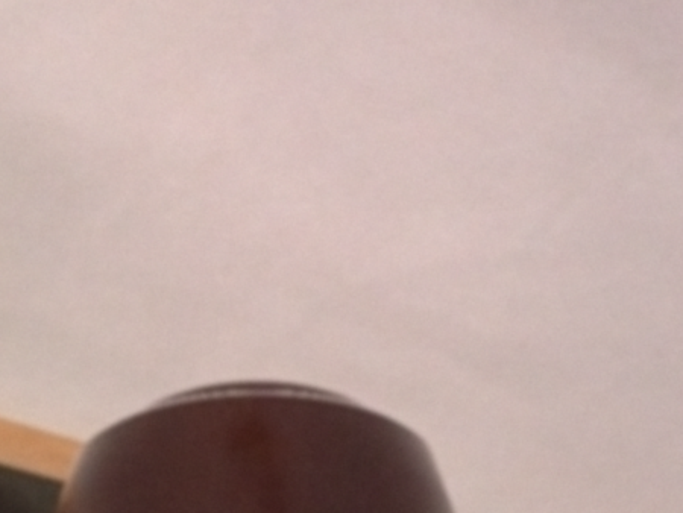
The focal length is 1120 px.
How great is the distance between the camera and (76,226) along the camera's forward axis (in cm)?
25.4

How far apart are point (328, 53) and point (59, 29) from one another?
0.169 feet

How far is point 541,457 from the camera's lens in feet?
1.09

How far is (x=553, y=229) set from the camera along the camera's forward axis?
0.26m

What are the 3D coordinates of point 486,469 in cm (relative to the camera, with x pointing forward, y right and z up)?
(33.9, 4.3, -6.3)

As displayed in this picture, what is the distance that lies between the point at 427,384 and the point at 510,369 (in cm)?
2.3

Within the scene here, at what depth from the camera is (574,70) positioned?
0.718 feet

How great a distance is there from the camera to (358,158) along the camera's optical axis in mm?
237

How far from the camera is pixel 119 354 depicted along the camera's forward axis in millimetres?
293

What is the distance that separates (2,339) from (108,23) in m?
0.11

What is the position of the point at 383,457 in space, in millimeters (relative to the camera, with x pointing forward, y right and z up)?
(106, 4, -19)

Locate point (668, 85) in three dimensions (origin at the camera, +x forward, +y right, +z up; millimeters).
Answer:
(222, 64, 33)

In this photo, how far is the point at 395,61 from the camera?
217 millimetres

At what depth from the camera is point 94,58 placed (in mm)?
215

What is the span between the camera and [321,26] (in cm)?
21.0
